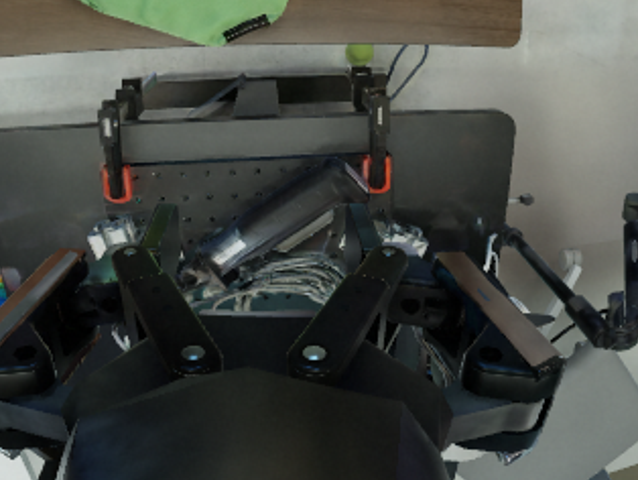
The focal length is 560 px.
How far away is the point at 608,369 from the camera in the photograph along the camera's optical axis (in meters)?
1.12

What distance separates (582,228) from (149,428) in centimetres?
164.1

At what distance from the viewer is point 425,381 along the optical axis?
11.9 cm

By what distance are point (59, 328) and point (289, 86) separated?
111.6cm

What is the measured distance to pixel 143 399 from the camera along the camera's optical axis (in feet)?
0.28

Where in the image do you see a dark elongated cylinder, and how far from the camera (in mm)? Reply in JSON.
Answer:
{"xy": [303, 196], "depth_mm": 531}

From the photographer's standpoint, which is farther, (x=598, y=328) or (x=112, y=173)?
(x=112, y=173)

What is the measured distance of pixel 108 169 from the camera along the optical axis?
516 mm

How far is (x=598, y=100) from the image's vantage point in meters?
1.35

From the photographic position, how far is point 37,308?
0.13 meters

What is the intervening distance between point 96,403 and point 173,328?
0.081 ft

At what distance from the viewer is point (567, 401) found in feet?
3.75

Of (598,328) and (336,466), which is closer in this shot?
(336,466)

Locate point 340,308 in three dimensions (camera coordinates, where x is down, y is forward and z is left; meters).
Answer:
(0.016, 0.131, -0.005)

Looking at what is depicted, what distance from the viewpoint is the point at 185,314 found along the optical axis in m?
0.13

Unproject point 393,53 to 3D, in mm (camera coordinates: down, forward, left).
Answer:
(-431, 1249, -179)

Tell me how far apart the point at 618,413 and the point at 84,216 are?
1.25 metres

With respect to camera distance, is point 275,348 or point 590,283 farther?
point 590,283
